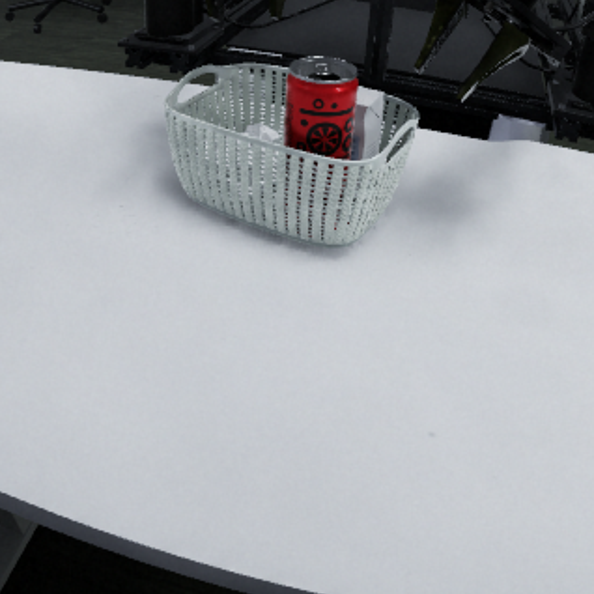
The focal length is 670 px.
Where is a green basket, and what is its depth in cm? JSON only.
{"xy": [253, 212], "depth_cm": 56.6}
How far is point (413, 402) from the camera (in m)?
0.431
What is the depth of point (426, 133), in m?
0.776
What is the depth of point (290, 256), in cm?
55.5
